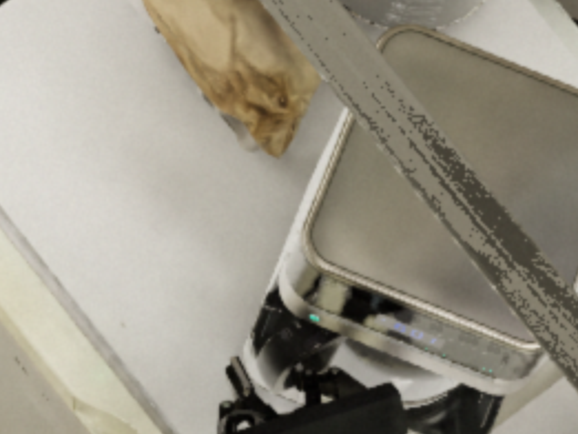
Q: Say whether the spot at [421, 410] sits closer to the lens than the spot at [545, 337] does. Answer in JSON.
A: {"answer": false}
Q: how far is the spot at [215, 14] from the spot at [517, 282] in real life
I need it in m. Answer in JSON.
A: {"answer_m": 1.83}
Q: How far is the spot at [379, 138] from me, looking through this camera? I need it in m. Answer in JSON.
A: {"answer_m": 1.71}
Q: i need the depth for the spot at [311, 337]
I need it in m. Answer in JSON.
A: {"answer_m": 3.32}
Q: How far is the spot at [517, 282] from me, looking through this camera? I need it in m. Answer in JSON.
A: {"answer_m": 1.70}
